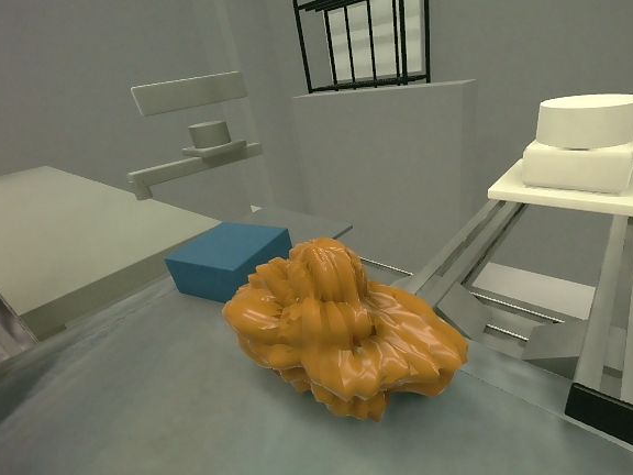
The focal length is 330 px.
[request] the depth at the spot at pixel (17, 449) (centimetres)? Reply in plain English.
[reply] Around 22.1 centimetres.
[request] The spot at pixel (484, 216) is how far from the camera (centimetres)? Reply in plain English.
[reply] The spot at pixel (484, 216) sits about 32.6 centimetres away.
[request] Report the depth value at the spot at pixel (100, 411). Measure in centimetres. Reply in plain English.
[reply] 23.3 centimetres.
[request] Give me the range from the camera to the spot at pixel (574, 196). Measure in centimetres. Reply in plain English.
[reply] I'd say 30.3 centimetres.
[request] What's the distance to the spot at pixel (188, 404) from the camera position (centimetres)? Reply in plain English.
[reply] That's 22.2 centimetres.
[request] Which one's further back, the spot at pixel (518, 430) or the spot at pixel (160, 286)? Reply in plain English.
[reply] That's the spot at pixel (160, 286).
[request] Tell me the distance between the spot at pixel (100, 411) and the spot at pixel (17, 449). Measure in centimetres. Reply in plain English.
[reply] They're about 4.3 centimetres apart.
